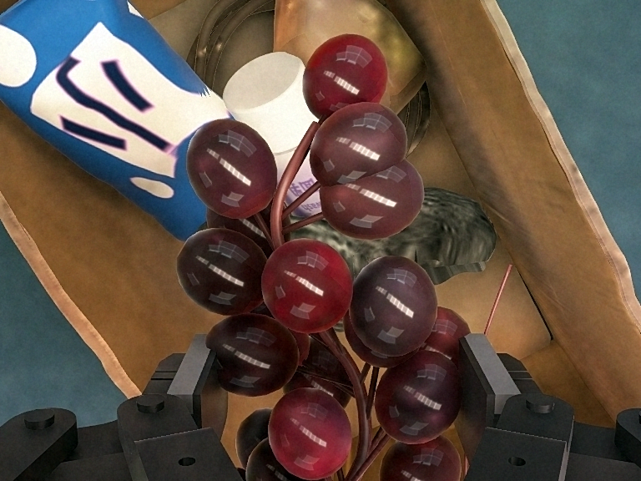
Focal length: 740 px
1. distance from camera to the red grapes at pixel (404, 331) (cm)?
15.4
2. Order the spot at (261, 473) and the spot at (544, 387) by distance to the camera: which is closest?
spot at (261, 473)
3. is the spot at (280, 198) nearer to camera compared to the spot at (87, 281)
Yep.
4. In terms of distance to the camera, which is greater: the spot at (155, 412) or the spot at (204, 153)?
spot at (204, 153)
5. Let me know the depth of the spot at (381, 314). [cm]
15.3
